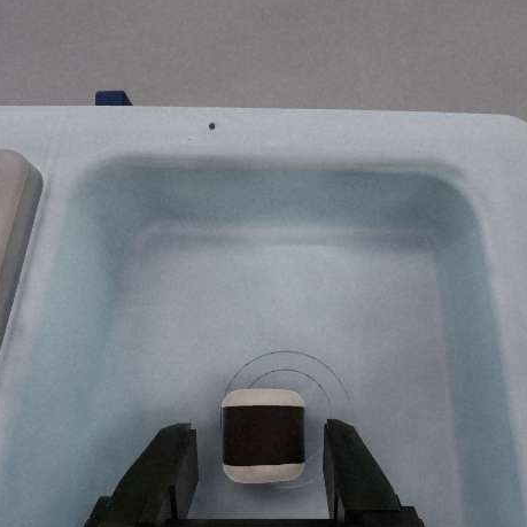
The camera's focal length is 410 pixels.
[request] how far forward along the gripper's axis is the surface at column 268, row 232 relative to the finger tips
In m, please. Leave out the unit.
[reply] 0.079
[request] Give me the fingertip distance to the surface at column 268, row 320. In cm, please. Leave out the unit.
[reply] 6.1
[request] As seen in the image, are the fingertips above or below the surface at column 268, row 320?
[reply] below
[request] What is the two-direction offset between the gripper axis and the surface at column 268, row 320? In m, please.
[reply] right: 0.003, then up: 0.033
